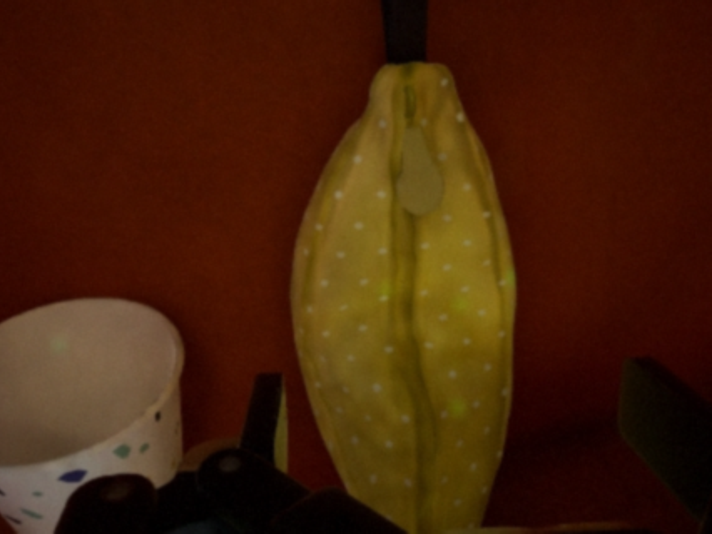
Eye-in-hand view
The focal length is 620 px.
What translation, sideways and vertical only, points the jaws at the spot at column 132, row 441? 3.8 in left, 1.5 in down.
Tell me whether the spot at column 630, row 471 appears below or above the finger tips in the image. Below.
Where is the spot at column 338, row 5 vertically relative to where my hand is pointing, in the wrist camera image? 4.1 in up.
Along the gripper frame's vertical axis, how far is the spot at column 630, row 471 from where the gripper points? 3.2 in down.
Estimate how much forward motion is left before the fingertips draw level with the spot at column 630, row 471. 2.8 in.
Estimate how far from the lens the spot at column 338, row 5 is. 8.3 in.
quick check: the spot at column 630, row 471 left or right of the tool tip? Right.
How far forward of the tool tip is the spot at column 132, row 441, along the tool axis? 1.2 in.
